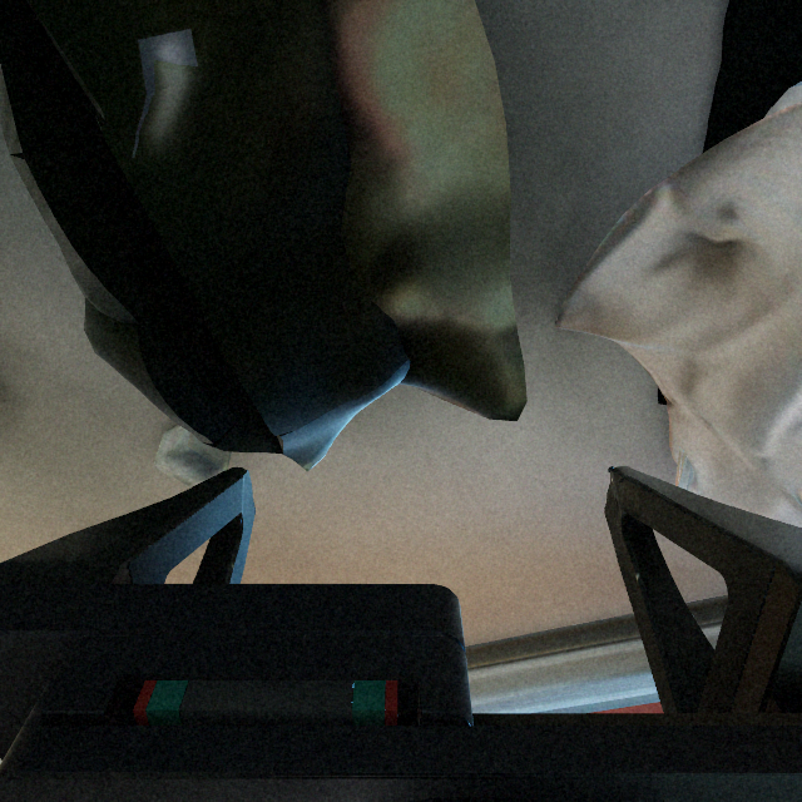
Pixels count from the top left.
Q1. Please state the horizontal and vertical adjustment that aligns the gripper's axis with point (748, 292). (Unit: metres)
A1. The gripper is lined up with point (748, 292) once it moves 0.158 m right and 0.000 m up.

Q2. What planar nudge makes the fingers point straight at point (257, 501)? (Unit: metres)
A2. The end effector points straight at point (257, 501) after shifting 0.132 m left and 0.242 m down.

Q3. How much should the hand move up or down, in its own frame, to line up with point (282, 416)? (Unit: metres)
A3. The gripper's vertical error to point (282, 416), expressed in its own frame, is 0.058 m down.

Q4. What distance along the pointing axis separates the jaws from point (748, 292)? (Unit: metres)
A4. The remaining forward travel before the fingers are even with point (748, 292) is 0.165 m.

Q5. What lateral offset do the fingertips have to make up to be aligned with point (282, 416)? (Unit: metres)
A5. Relative to the jaws, the side-to-side position of point (282, 416) is 0.066 m left.

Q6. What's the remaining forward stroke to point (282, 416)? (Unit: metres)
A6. In the pointing direction, the distance still to close between the jaws and point (282, 416) is 0.149 m.

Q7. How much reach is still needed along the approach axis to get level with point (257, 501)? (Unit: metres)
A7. The remaining forward travel before the fingers are even with point (257, 501) is 0.341 m.

